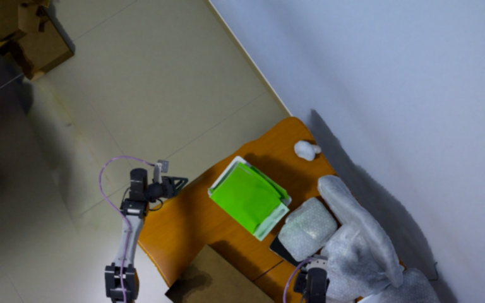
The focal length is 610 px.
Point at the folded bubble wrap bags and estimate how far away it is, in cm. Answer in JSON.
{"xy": [315, 233], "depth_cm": 215.4}
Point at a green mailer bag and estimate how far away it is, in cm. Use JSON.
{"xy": [258, 213], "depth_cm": 219.0}
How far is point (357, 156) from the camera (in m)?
2.348
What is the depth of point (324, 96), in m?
2.245
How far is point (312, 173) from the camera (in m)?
2.321
